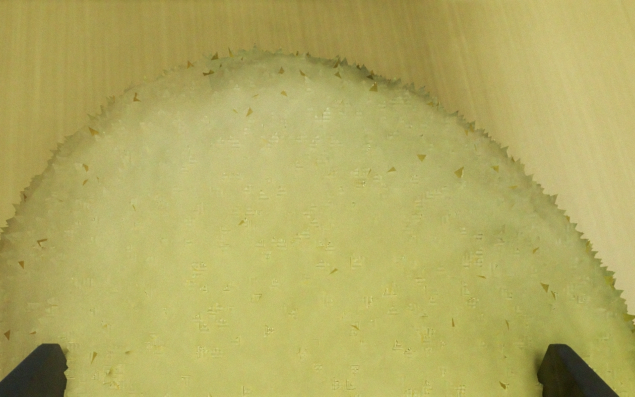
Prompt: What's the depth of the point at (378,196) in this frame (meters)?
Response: Estimated at 0.126 meters.

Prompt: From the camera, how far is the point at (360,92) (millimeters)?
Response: Around 151 millimeters.

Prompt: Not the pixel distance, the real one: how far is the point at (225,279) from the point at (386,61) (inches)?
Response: My estimate is 7.1 inches.

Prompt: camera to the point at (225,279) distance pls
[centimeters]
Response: About 11.5 centimeters.

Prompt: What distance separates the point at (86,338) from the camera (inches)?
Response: I'd say 4.6 inches.

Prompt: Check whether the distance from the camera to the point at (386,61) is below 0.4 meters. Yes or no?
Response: Yes.

